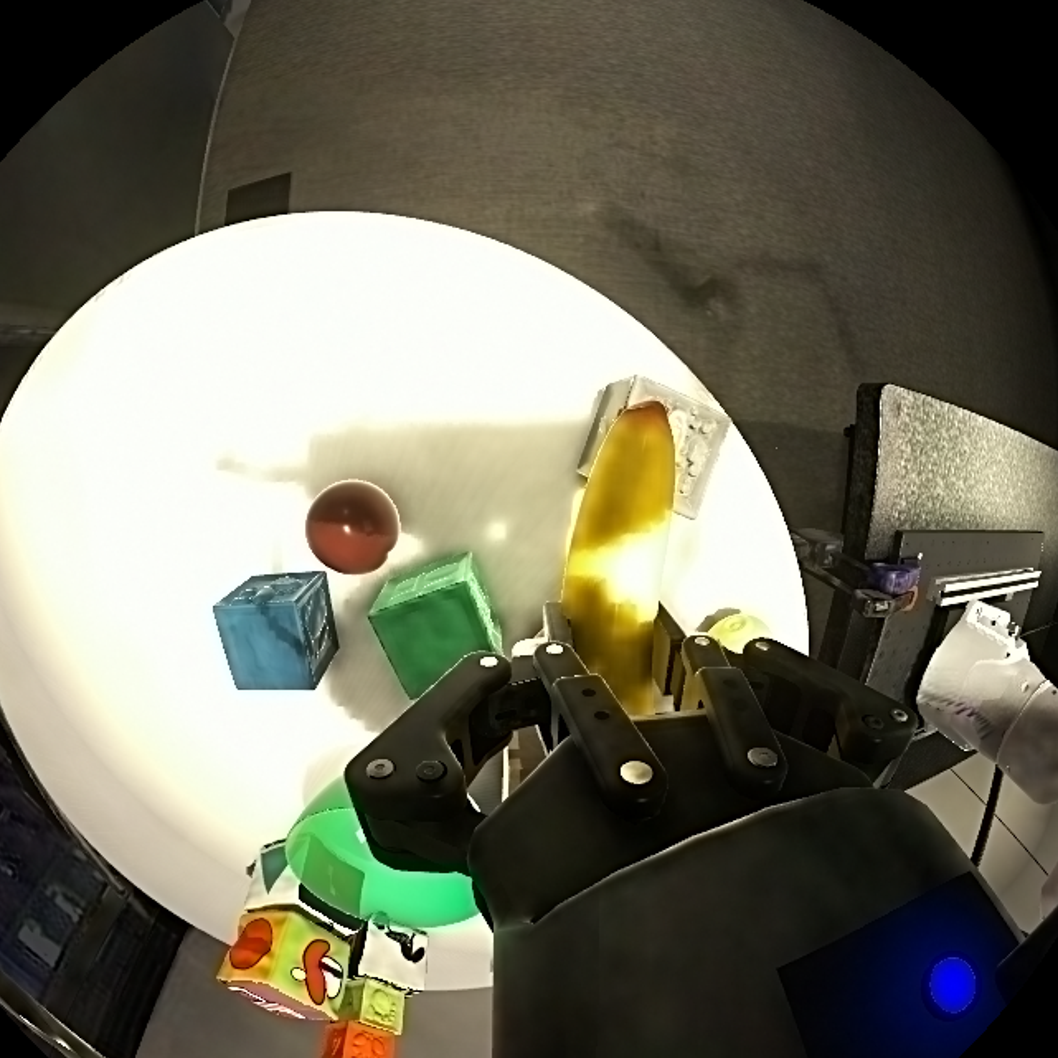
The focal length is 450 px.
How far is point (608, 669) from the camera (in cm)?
14.4
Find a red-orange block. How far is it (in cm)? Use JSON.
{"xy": [342, 1052], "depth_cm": 24.1}
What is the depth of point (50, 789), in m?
0.349
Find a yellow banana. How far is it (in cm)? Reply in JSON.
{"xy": [621, 469], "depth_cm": 13.9}
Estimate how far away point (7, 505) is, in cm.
22.8
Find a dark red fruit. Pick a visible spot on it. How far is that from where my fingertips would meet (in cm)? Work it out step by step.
Where the fingertips would meet: pixel (600, 623), depth ≈ 17.2 cm
Dark red fruit: pixel (347, 514), depth ≈ 20.7 cm
Ahead = object depth − fingertip depth = 20.7 − 17.2 = 3.5 cm
Right of the fingertips ≈ -11.2 cm
Down from the fingertips ≈ -4.9 cm
Distance = √(ahead² + right² + down²) = √(3.5² + (-11.2)² + (-4.9)²) = 12.7 cm
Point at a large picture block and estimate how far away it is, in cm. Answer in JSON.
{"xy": [264, 964], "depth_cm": 21.6}
